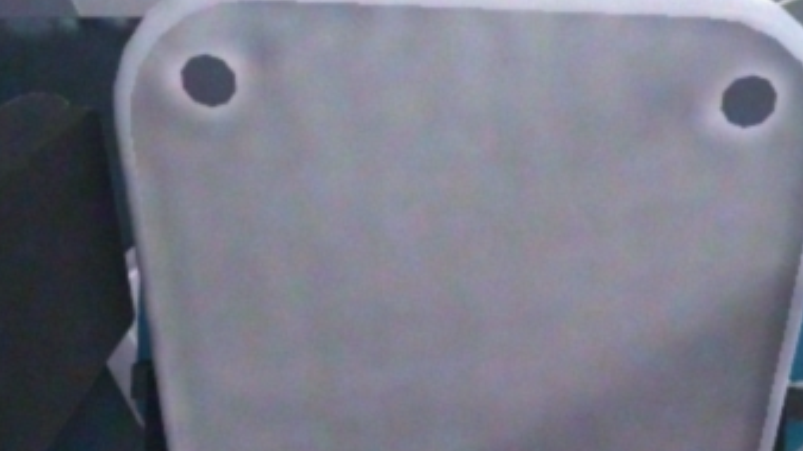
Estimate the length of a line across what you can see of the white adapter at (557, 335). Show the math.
Actual size ≈ 5.8 cm
Endpoints: (149, 335), (798, 335)
Apparent size = 798 − 149 = 649 px
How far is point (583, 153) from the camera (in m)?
0.068
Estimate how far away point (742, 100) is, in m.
0.065
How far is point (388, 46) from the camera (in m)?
0.064
